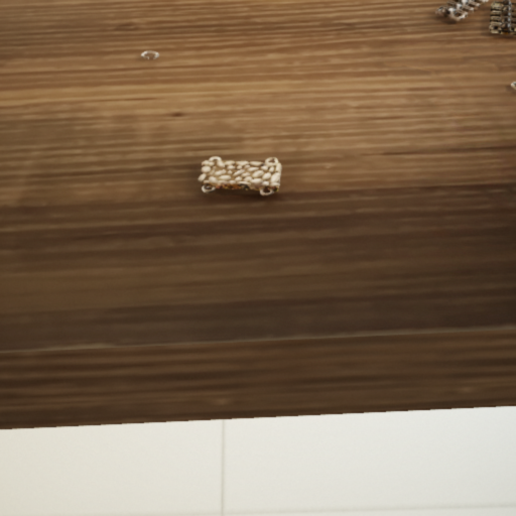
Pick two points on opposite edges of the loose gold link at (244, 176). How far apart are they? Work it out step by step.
True size ≈ 2.8 cm
Opposite edges: (200, 175), (279, 177)
Size in pixels = sqrt((279 - 200)^2 + (177 - 175)^2) = 79 px
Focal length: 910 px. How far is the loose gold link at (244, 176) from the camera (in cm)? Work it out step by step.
Depth = focal length * true size / size in pixels = 910 * 2.8 / 79 = 32.3 cm
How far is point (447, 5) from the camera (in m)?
0.413
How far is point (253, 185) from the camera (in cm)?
31.5
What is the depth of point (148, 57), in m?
0.384
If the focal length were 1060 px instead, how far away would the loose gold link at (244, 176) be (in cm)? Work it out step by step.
Depth = focal length * true size / size in pixels = 1060 * 2.8 / 79 = 37.6 cm
